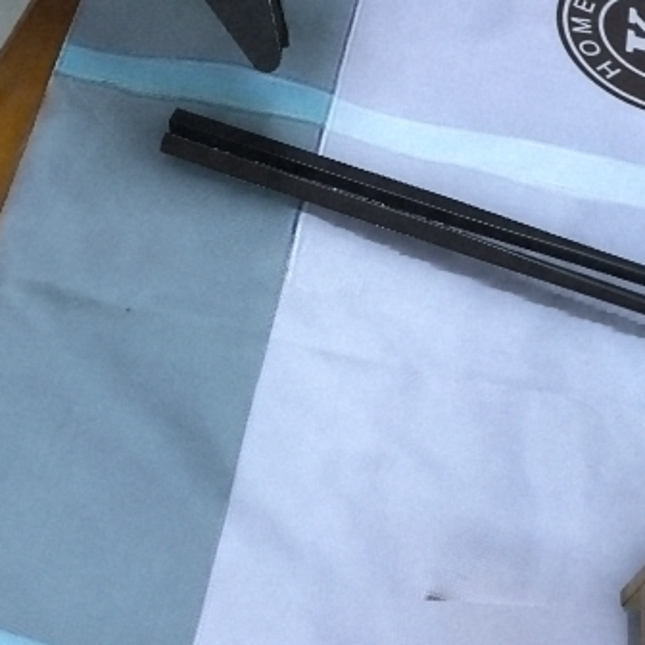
- the point at 156,417 camera distance (inches): 10.6
- the point at 267,613 z distance from camera (inches): 9.7
- the point at 156,417 ↔ the point at 2,336 distance (inches): 2.1
- further back: the point at 425,233 or the point at 233,33: point at 425,233
